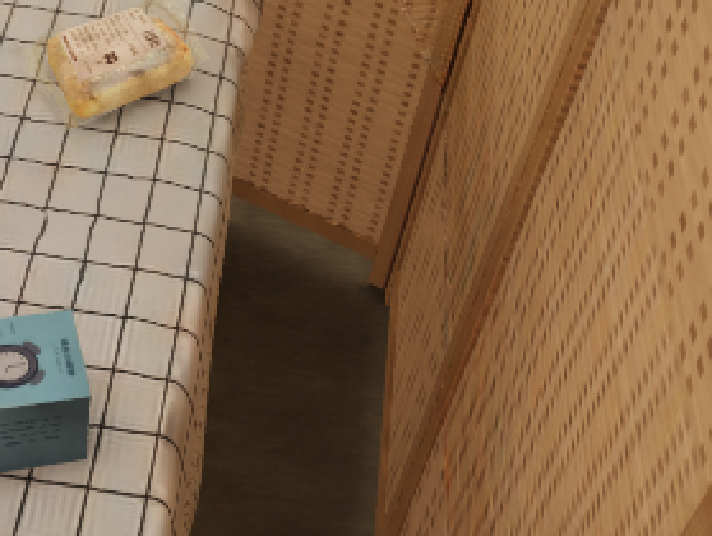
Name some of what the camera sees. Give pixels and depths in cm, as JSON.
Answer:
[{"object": "clear food bag", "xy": [154, 52], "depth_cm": 112.2}, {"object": "blue box", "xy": [6, 404], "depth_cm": 83.4}]

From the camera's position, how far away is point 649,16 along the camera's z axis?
91.7cm

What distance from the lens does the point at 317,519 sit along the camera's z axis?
1772 mm

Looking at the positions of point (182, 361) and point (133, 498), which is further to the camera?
point (182, 361)

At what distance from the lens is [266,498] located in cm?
177.9

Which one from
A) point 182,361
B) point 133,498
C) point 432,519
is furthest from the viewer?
point 432,519

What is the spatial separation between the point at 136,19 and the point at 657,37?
1.496ft

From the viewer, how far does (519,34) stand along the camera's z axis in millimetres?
1342

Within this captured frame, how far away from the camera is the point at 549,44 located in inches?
47.29

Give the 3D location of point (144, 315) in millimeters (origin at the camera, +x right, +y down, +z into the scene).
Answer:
(-151, 34, 989)

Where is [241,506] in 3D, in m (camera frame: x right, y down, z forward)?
(-0.145, 0.301, 1.765)

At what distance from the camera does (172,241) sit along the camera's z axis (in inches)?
41.07

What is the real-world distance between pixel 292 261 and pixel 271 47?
1.170 ft

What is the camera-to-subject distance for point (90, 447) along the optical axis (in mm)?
907

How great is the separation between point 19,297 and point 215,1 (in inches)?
15.53

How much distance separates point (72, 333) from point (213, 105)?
0.339m

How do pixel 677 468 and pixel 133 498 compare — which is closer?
pixel 677 468

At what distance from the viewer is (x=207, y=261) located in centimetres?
104.7
